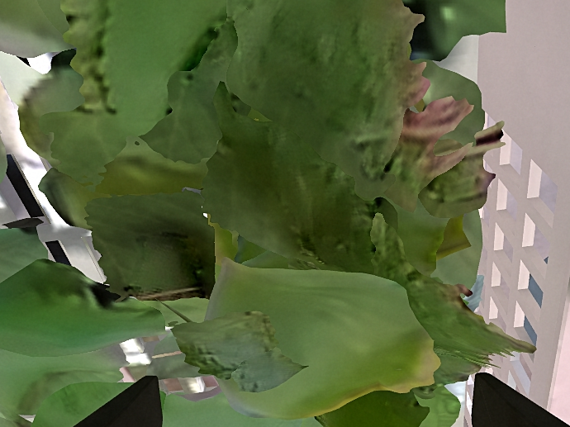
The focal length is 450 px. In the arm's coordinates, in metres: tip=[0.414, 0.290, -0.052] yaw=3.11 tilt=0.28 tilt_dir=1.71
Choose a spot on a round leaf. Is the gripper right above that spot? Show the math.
Round leaf: at (362, 342)
Where the gripper would land: (311, 329)
Gap right in the image ≈ 0.014 m
Gap up in the image ≈ -0.001 m
Image right, in the arm's axes = (cos(yaw), sin(yaw)) = (cos(3.11), sin(3.11)) = (-1.000, 0.032)
Image up, in the arm's axes = (-sin(yaw), cos(yaw)) = (-0.032, -1.000)
Move = gap right × image right + gap up × image up = 0.014 × (-1.000, 0.032) + (-0.001) × (-0.032, -1.000) = (-0.014, 0.001) m
New position = tip + move = (0.414, 0.290) + (-0.014, 0.001) = (0.400, 0.291) m
Length of the move = √((-0.014)² + 0.001²) = 0.014 m
Lined up (within 0.02 m)? 0.014 < 0.02, so yes
